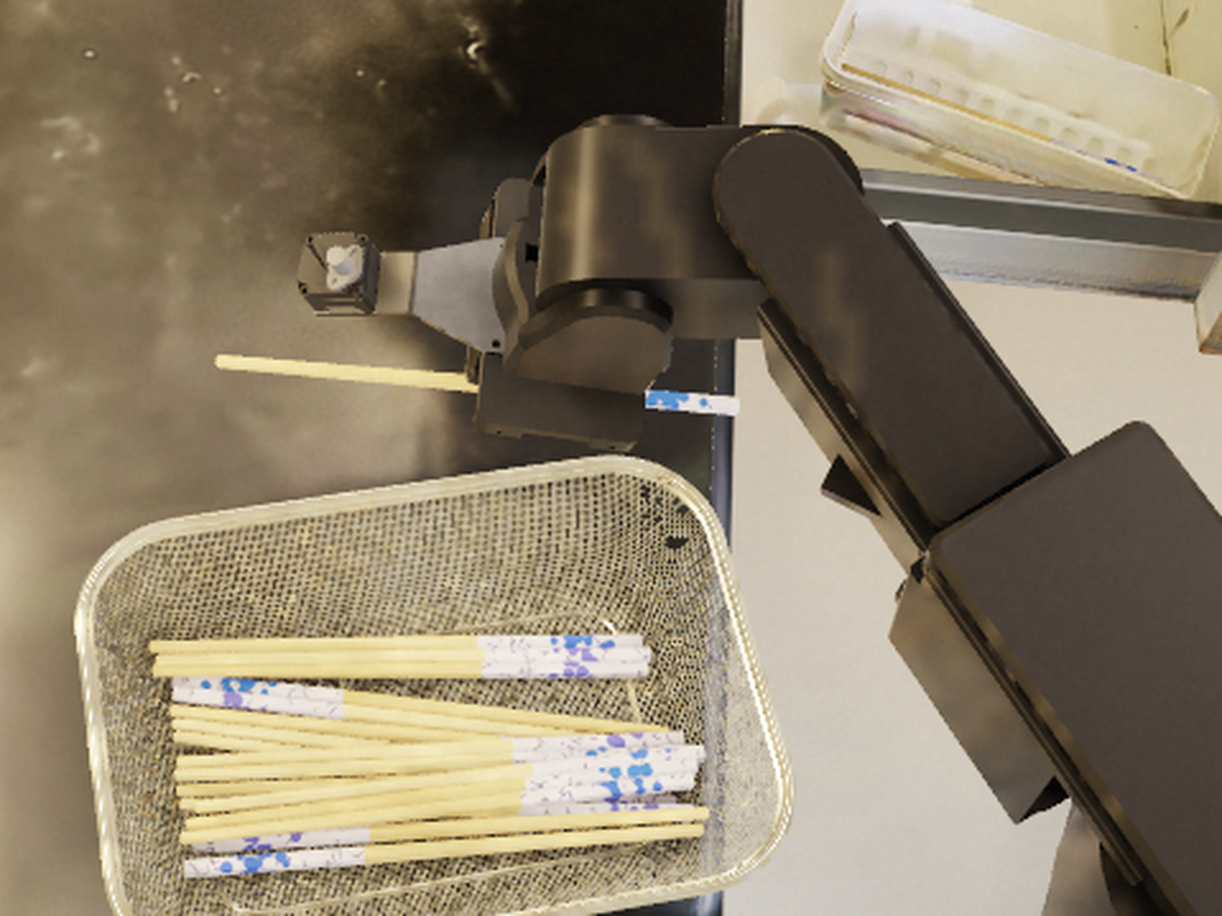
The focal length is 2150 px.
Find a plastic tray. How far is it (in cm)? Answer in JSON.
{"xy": [914, 36], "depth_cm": 145.0}
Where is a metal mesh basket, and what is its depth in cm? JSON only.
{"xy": [748, 654], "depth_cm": 93.9}
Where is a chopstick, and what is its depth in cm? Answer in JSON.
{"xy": [424, 381], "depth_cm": 92.9}
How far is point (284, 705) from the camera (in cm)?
97.3
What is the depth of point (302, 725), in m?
0.970
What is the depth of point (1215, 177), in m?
1.379
